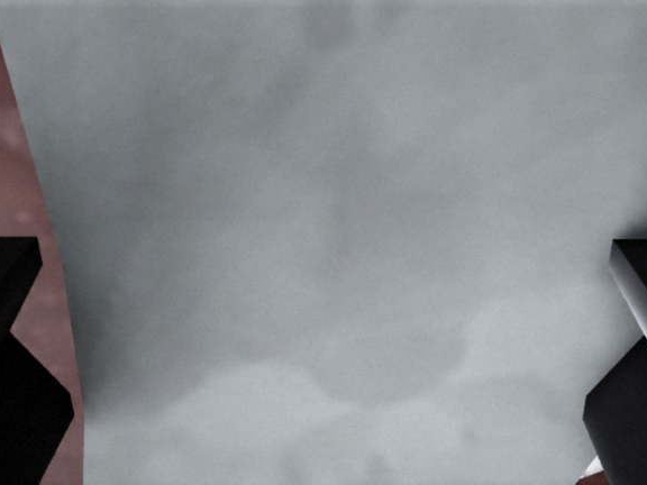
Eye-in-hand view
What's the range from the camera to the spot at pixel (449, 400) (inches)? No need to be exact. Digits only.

3

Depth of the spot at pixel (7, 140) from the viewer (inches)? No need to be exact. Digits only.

4

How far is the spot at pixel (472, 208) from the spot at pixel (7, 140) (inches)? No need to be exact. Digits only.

3

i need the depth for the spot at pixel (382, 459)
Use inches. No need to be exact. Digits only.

3

